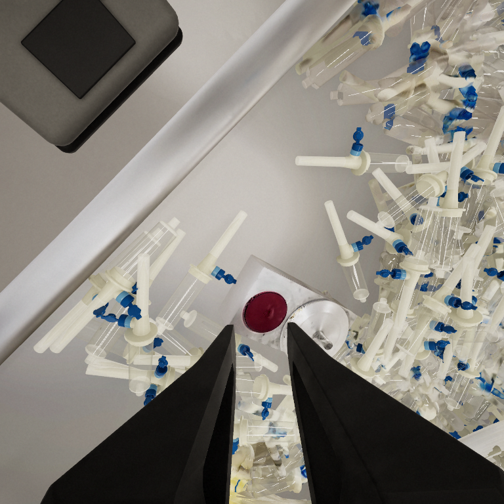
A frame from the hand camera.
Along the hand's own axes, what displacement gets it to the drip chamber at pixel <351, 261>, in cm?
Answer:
It's 7.5 centimeters right, 1.9 centimeters down and 10.5 centimeters forward.
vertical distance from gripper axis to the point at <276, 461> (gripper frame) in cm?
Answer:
Go 17.6 centimeters down.
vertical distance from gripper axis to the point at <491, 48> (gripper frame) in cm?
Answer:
Go 12.3 centimeters up.
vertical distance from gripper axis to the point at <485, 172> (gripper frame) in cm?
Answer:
Go 4.8 centimeters up.
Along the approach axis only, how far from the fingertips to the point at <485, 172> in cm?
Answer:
Looks like 10.5 centimeters.
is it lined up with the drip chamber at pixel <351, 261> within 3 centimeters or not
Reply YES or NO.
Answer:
NO
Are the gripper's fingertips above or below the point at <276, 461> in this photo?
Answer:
The gripper's fingertips appear above the point at <276, 461> in the photo.
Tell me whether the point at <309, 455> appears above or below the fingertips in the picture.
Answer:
In the picture, the point at <309, 455> is below the fingertips.
